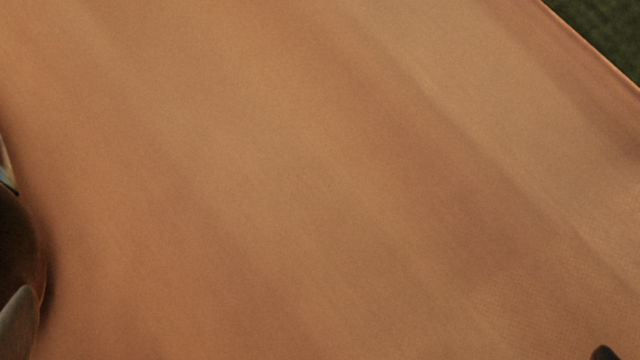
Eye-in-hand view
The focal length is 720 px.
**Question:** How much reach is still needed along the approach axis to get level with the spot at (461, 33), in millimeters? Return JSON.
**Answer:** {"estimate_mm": 168}

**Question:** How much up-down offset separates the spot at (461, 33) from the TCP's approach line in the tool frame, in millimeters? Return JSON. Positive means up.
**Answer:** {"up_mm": 10}

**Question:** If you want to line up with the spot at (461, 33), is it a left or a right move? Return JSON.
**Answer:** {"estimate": "right"}

